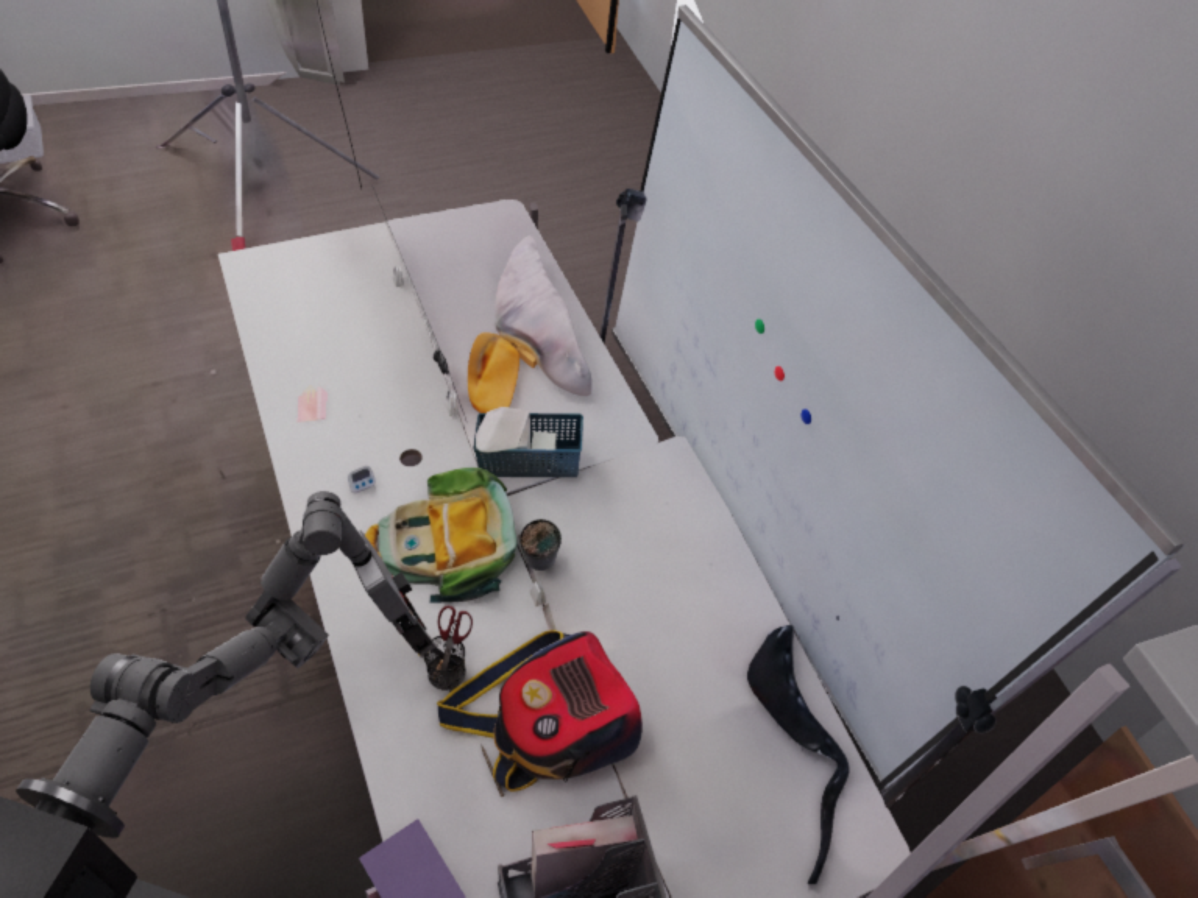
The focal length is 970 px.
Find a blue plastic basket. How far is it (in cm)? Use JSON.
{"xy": [568, 460], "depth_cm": 251.7}
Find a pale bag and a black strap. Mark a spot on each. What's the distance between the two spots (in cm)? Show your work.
Pale bag: at (521, 298), depth ≈ 286.7 cm
Black strap: at (766, 663), depth ≈ 224.4 cm
Offset in the image plane ≈ 112.7 cm
Depth offset = 286.7 - 224.4 = 62.3 cm
Distance = √(offset in the image plane² + depth offset²) = √(112.7² + 62.3²) = 128.8 cm
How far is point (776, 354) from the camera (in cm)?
210.0
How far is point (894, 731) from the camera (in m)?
2.04
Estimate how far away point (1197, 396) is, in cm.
242.9
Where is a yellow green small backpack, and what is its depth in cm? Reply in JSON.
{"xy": [467, 513], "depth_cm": 242.8}
